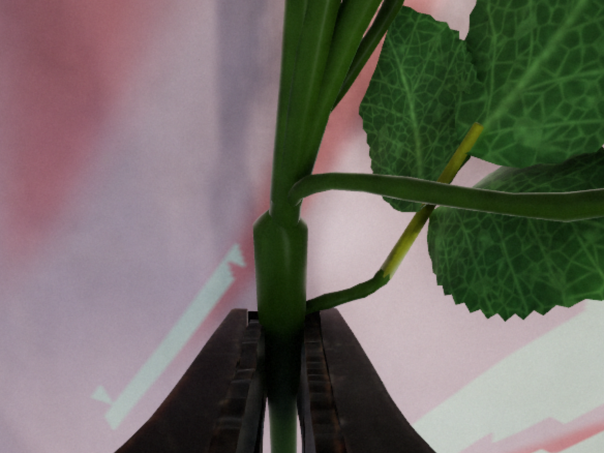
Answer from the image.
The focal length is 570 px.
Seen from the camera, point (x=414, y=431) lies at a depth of 0.058 m.
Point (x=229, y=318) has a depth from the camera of 0.088 m.
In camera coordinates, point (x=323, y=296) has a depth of 0.085 m.
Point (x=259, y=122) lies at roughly 0.091 m from the camera.
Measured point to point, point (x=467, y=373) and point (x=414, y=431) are 0.079 m apart.
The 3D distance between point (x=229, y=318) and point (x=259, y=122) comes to 0.031 m.
